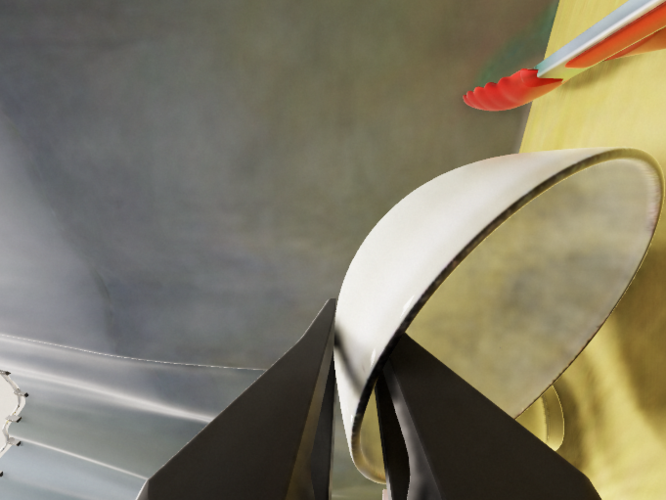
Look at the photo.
pixel (371, 110) observed depth - 22.8 cm.
depth at the white bowl located at (563, 261) - 12.1 cm.
camera depth of pixel (620, 88) - 12.9 cm.
